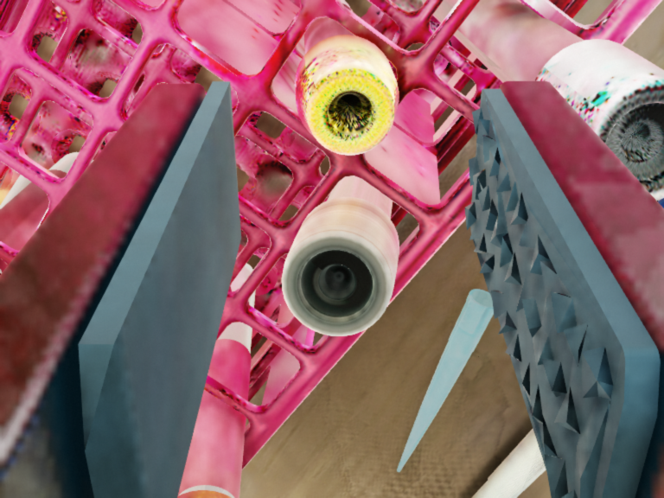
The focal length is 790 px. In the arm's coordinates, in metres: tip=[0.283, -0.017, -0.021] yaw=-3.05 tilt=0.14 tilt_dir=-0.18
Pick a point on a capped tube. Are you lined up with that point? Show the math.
Capped tube: at (316, 283)
Spot straight below the gripper: (372, 105)
Offset right in the image ~ -0.006 m
Offset up in the image ~ -0.020 m
Image right, in the arm's axes = (cos(yaw), sin(yaw)) = (cos(-3.05), sin(-3.05)) = (-0.996, -0.091)
Image up, in the arm's axes = (-sin(yaw), cos(yaw)) = (0.091, -0.996)
Move = offset right * image right + offset up * image up = -0.006 * (-0.996, -0.091) + (-0.020) * (0.091, -0.996) = (0.004, 0.020) m
New position = tip + move = (0.283, -0.017) + (0.004, 0.020) = (0.287, 0.003) m
Distance to move = sqrt(0.004**2 + 0.020**2) = 0.02040 m
Lined up (within 0.02 m)? 0.02040 >= 0.02, so no
